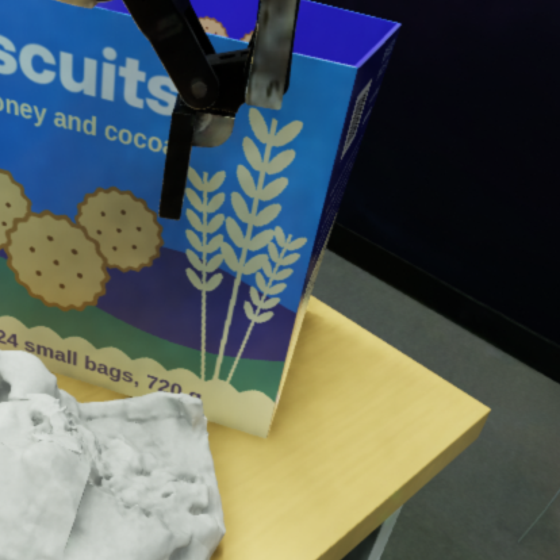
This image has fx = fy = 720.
**Question:** Quick one: the spot at pixel column 311, row 91 or the spot at pixel column 375, row 413, which is farther out from the camera?
Options: the spot at pixel column 375, row 413 | the spot at pixel column 311, row 91
**Answer:** the spot at pixel column 375, row 413

**Question:** Assess if the spot at pixel column 58, row 263 is at a larger distance from the camera than the spot at pixel column 433, row 158.
Options: Yes | No
**Answer:** No

**Question:** Order the spot at pixel column 175, row 326 and the spot at pixel column 486, row 134 by distance to the camera: which is closest?
Options: the spot at pixel column 486, row 134 | the spot at pixel column 175, row 326
**Answer:** the spot at pixel column 175, row 326

**Question:** How far away from the viewer does the spot at pixel column 208, row 192 sit?
Options: 753 mm | 1502 mm | 189 mm | 377 mm
**Answer:** 377 mm

**Question:** Kindly provide the distance between the spot at pixel column 433, row 158 and the spot at pixel column 375, row 413.
Options: 780 mm | 1657 mm
**Answer:** 1657 mm

